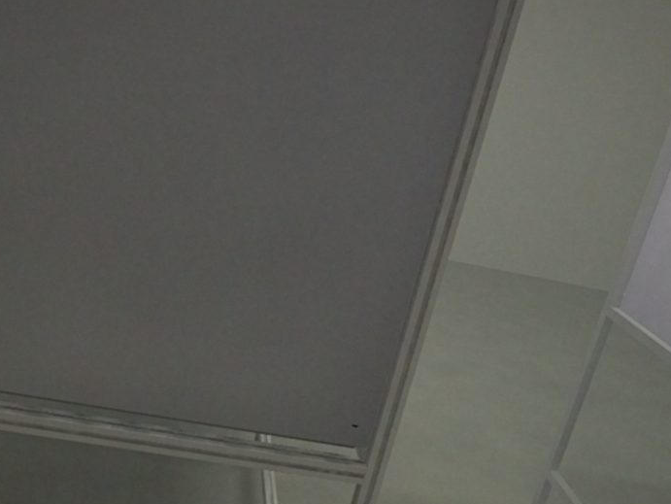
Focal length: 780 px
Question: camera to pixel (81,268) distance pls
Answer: The depth of pixel (81,268) is 1046 millimetres.

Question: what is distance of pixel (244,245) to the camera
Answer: The range from the camera to pixel (244,245) is 1068 millimetres.

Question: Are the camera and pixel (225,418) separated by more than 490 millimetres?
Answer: yes

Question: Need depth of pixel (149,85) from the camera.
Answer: The estimated depth of pixel (149,85) from the camera is 991 millimetres.

